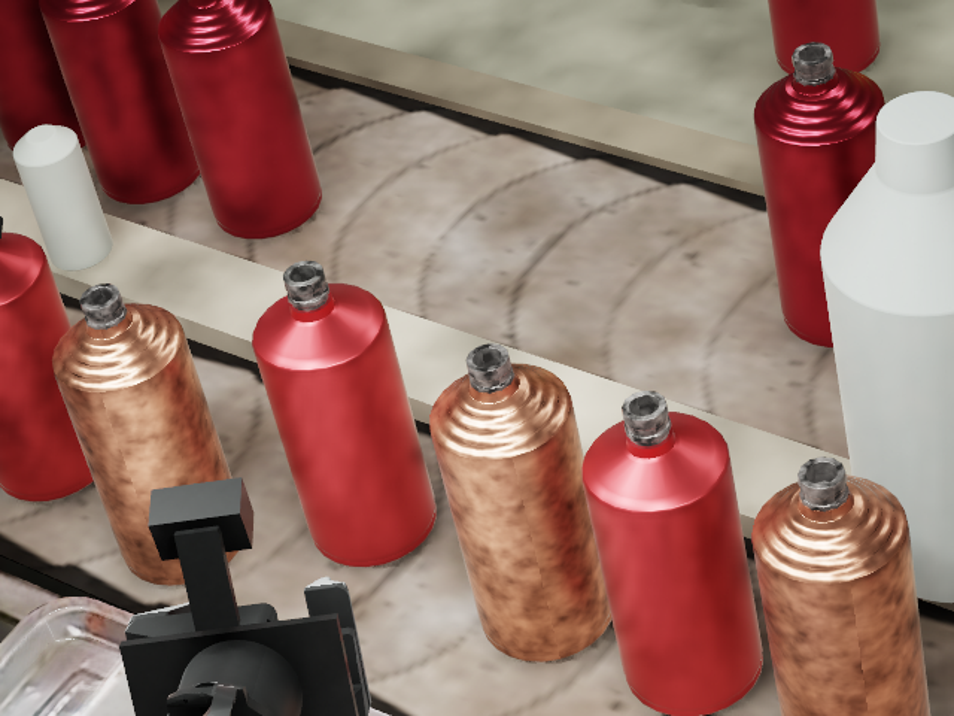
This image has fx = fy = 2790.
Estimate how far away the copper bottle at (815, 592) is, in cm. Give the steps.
Physical size: about 7.8 cm
Edge pixels: (761, 599), (914, 581)
Size in the image = sqrt((914 - 761)^2 + (599 - 581)^2) = 154 px
Distance = focal length * physical size / size in the image = 2790 * 7.8 / 154 = 141.3 cm
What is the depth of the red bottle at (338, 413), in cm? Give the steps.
Physical size: about 7.9 cm
Edge pixels: (279, 432), (406, 393)
Size in the image = sqrt((406 - 279)^2 + (432 - 393)^2) = 133 px
Distance = focal length * physical size / size in the image = 2790 * 7.9 / 133 = 165.7 cm
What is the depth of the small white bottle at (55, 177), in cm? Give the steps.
Physical size: about 10.8 cm
Edge pixels: (37, 126), (88, 268)
Size in the image = sqrt((88 - 37)^2 + (268 - 126)^2) = 151 px
Distance = focal length * physical size / size in the image = 2790 * 10.8 / 151 = 199.5 cm
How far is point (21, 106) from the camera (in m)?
2.054
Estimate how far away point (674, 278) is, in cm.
184.9
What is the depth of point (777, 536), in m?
1.408
